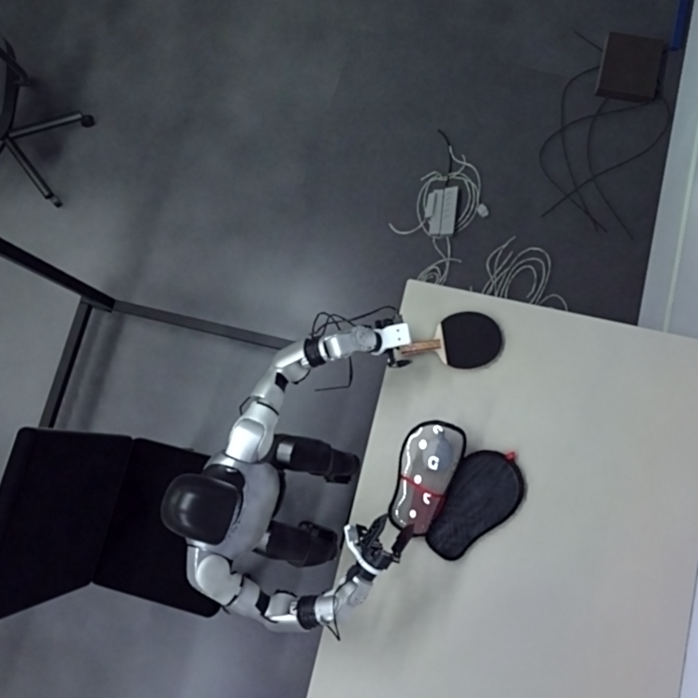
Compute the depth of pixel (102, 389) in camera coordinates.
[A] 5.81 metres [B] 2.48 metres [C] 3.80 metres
B
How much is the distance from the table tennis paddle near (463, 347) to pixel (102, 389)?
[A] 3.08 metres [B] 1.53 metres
B
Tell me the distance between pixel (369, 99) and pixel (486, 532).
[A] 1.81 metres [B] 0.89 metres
A
